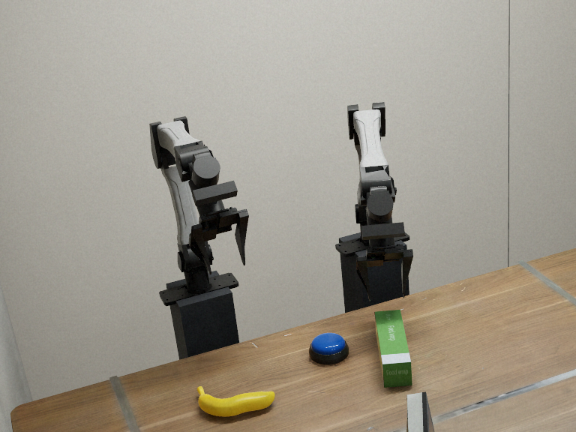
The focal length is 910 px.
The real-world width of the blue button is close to 0.1 metres.
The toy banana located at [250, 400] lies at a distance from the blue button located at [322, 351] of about 0.2 metres.
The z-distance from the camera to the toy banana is 1.8 metres.
